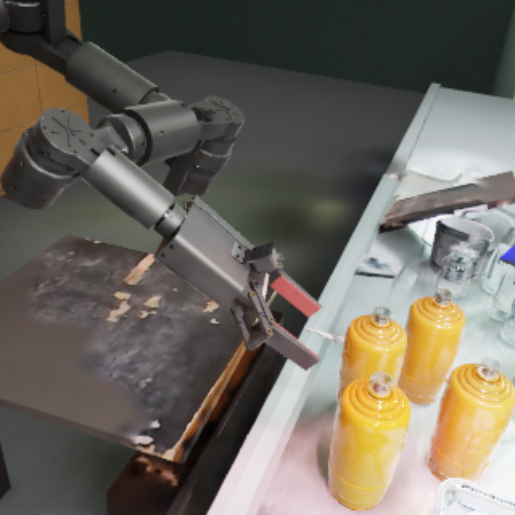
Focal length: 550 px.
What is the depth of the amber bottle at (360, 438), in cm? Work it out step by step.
Real size ≈ 8.5 cm
Edges: (331, 432), (402, 448)
Apparent size = √((402 - 331)² + (448 - 432)²) = 73 px
Depth = focal length · real size / apparent size = 550 · 8.5 / 73 = 64.0 cm
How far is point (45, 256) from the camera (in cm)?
147.2
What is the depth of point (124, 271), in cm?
144.8
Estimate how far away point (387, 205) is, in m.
1.54
